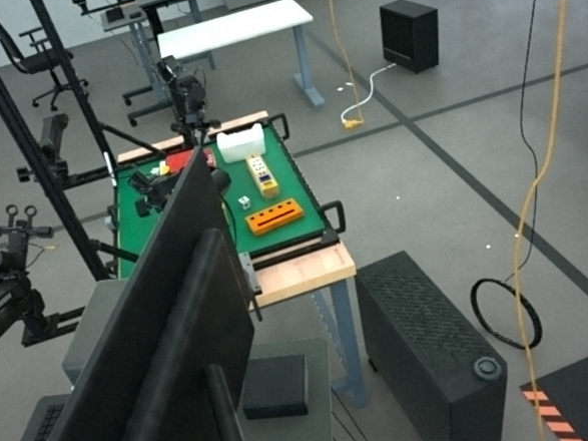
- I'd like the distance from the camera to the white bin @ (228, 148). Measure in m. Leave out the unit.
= 2.18
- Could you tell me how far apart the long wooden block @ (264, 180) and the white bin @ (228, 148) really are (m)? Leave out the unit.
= 0.30
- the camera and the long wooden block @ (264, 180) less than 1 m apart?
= No.
